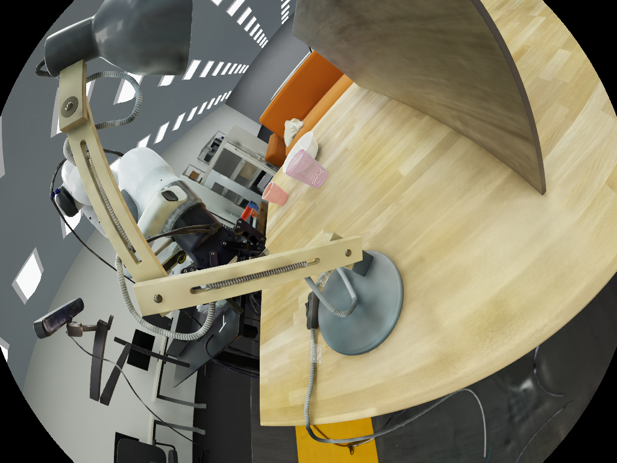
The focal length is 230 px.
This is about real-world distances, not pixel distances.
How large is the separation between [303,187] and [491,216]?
507 mm

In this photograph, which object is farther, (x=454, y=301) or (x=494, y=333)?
(x=454, y=301)

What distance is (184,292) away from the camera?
0.18 meters

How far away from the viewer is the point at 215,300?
0.19m

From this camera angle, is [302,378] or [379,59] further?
[302,378]

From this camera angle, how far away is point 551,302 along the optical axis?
4.06 inches

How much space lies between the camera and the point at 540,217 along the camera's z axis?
135 millimetres

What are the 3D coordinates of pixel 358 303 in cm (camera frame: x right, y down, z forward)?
(6.5, 9.4, 28.0)

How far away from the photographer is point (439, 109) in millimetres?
250

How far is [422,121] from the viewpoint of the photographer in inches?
13.24

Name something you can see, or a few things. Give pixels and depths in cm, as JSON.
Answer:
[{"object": "black cord switch", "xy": [315, 302], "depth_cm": 35.0}, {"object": "desk lamp", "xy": [150, 28], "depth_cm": 10.1}, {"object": "dark wooden divider board", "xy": [419, 61], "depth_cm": 17.0}, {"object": "purple cup", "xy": [316, 172], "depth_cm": 52.5}, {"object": "pink mug", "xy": [274, 192], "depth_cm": 66.6}]

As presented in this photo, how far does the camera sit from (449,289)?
0.20 meters

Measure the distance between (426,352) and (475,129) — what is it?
0.25 m

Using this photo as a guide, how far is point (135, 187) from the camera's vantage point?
28.6cm

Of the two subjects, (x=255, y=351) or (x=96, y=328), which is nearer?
(x=96, y=328)

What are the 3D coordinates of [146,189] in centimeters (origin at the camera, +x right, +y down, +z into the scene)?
(-25.5, -6.6, 28.9)

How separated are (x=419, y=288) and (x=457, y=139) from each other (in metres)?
0.22

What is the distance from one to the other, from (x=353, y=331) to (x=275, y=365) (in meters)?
0.20
